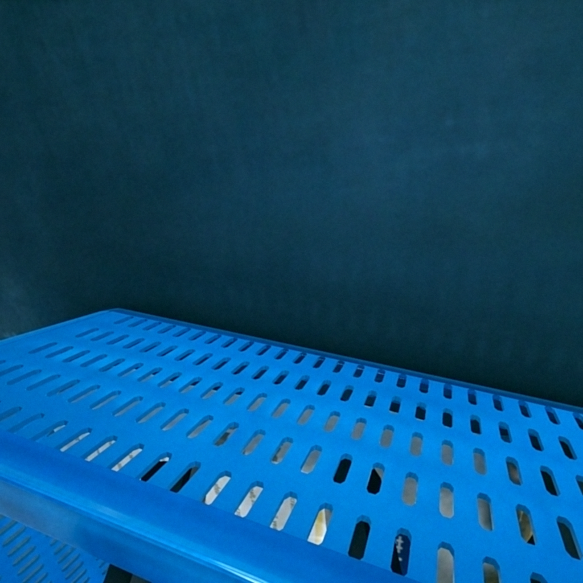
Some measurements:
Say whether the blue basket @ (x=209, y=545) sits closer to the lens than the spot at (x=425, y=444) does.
yep
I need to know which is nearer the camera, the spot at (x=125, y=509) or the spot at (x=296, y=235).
The spot at (x=125, y=509) is in front.
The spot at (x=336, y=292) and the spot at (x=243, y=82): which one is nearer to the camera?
It looks like the spot at (x=243, y=82) is nearer.
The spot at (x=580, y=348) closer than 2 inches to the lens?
nope
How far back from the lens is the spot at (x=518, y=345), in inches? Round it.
Depth: 5 inches.
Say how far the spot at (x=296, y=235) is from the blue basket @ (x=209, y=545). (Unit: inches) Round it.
Approximately 4 inches.
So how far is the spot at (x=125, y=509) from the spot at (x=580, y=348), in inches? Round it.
5 inches or so.
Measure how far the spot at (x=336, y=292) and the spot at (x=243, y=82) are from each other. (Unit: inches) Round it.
About 3 inches apart.
